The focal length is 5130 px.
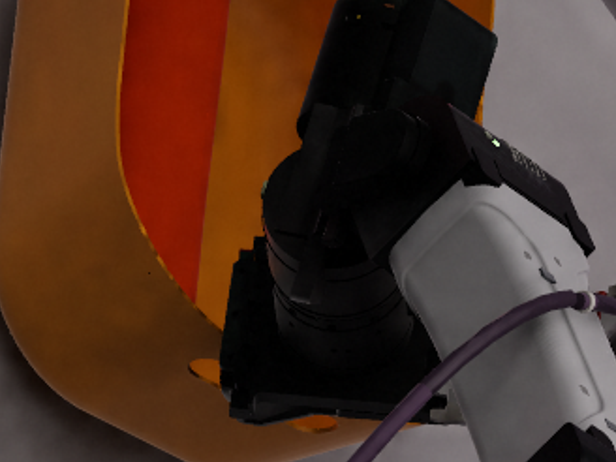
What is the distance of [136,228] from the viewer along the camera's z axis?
2149 mm

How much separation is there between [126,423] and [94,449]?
0.031 m

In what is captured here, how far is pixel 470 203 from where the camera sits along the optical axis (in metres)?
1.933

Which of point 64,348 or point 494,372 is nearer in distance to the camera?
point 494,372

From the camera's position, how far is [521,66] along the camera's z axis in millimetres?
2578

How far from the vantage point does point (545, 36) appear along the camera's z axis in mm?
2601

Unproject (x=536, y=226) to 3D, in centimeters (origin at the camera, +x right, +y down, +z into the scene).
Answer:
(8.6, -0.2, 194.1)

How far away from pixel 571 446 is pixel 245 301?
0.375m

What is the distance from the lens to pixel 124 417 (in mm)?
2239

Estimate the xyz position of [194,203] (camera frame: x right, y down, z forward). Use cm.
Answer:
(-5.1, -1.2, 229.7)

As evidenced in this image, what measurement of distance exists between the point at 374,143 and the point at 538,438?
0.186m

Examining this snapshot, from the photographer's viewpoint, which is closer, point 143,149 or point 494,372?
point 494,372

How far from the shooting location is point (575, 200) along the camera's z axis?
2572 millimetres

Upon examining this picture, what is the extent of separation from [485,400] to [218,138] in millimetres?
537

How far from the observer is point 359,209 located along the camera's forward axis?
198.2cm

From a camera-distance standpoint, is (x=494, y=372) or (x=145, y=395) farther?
(x=145, y=395)

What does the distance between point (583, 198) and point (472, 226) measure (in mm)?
653

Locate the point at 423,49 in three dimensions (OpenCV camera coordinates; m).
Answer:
(0.046, -0.072, 2.039)

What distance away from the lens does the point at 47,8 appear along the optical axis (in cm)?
227.4

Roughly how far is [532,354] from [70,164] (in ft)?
1.256

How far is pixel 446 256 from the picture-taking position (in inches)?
76.05
